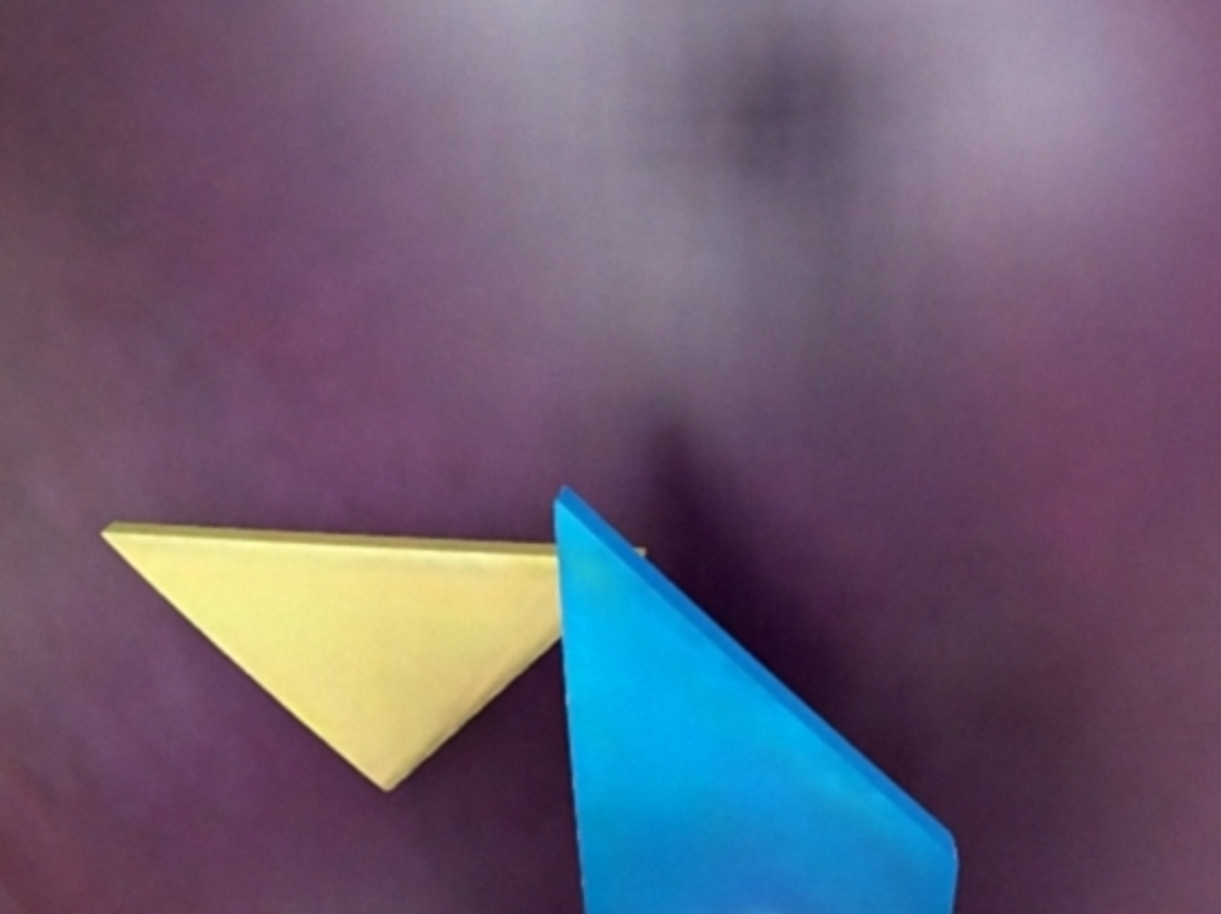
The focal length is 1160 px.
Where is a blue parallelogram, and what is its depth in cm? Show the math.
Pixel: (695, 788)
Edges: (583, 891), (956, 861)
Apparent span = √((956 - 583)² + (891 - 861)²) = 374 px
True span ≈ 3.3 cm
Depth = focal length × true span / apparent span = 1160 × 3.3 / 374 = 10.2 cm
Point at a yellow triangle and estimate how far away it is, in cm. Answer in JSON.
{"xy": [420, 613], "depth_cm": 12.9}
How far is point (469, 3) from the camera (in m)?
0.109
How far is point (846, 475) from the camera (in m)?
0.127
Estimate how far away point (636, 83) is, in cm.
11.2
